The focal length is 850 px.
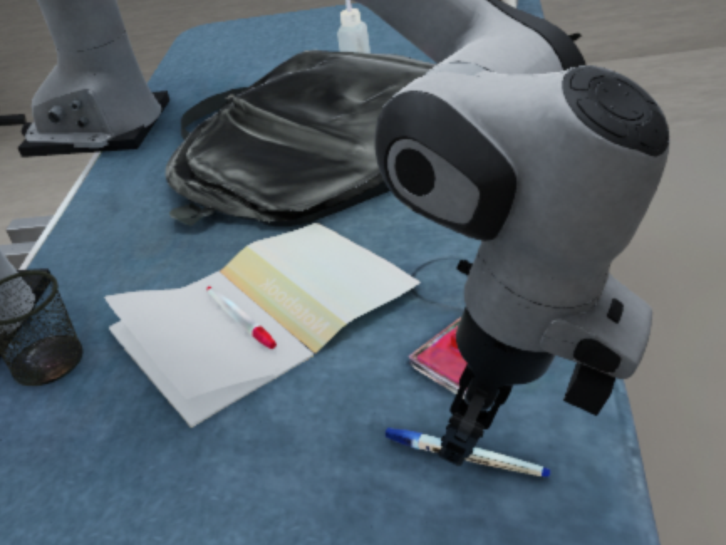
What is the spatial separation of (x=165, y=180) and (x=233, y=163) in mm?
143

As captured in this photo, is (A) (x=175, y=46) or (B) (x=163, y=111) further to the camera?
(A) (x=175, y=46)

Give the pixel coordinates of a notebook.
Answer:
(317, 292)

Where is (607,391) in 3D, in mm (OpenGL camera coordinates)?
(165, -81, -580)

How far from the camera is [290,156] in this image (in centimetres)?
116.5

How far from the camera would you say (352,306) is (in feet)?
3.028

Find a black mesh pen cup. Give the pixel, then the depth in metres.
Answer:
(64, 359), 0.937 metres

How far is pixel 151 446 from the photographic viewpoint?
2.673 feet

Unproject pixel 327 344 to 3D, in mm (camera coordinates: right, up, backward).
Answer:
(-37, -76, -901)

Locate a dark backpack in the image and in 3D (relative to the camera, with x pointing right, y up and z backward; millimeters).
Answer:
[275, 165], at (-117, 143, -1149)

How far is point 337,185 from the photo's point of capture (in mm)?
1107

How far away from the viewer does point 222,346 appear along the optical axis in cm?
90.3

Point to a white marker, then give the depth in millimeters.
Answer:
(527, 467), 723 millimeters

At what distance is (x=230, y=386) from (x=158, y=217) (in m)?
0.384

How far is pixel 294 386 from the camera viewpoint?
856mm

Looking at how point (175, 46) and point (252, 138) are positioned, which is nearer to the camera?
point (252, 138)

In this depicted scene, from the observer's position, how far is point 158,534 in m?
0.729

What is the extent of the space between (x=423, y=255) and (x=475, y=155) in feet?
1.598

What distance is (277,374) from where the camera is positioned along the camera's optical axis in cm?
87.0

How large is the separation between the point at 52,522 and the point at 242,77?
0.944m
